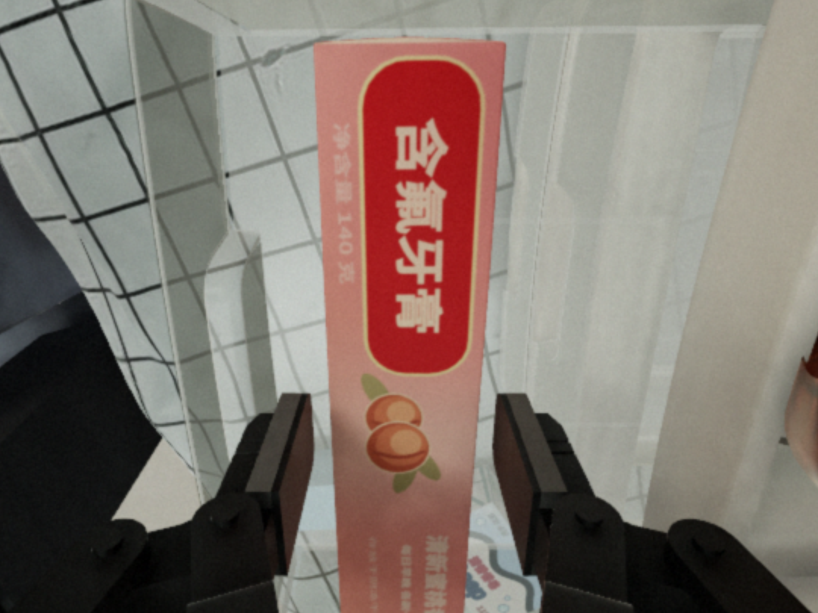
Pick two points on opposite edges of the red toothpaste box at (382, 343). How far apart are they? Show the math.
Actual span ≈ 3.8 cm
Edge pixels: (327, 343), (484, 343)
Apparent span = 484 - 327 = 157 px
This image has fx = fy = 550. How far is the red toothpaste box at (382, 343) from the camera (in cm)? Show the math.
Depth = focal length × actual span / apparent span = 550 × 3.8 / 157 = 13.3 cm
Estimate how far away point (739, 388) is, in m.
0.106
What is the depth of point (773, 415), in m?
0.100
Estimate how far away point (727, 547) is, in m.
0.092
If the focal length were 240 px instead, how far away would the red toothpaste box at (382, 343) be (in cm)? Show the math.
Depth = focal length × actual span / apparent span = 240 × 3.8 / 157 = 5.8 cm
